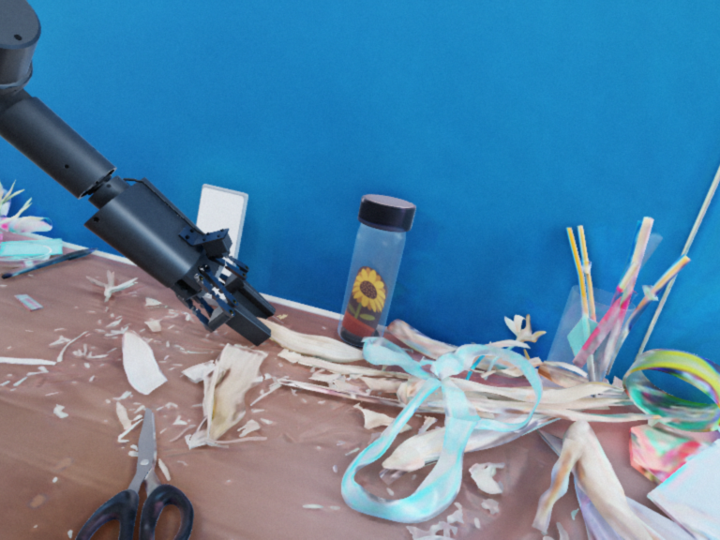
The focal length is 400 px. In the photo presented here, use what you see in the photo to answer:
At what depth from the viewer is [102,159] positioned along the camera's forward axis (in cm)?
39.1

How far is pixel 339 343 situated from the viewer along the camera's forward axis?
490 mm

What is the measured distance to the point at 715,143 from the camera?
1.410 feet

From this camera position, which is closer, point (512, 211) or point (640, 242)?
point (640, 242)

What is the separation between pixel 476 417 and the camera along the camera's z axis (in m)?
0.350

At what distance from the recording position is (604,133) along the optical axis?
1.487 feet

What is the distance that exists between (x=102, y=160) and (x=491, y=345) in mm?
447

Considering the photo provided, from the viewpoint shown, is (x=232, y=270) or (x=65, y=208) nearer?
(x=232, y=270)

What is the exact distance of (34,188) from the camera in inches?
26.07

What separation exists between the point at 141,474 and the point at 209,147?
1.421 feet

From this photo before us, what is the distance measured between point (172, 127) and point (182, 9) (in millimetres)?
151

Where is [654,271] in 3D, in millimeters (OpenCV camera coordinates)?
(367, 2, 477)

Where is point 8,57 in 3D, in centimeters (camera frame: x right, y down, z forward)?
(-26.1, -15.8, 30.6)

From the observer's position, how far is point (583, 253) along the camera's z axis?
48.0cm

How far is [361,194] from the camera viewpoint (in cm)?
53.9

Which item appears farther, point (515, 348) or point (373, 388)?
point (515, 348)

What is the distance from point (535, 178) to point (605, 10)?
0.617ft
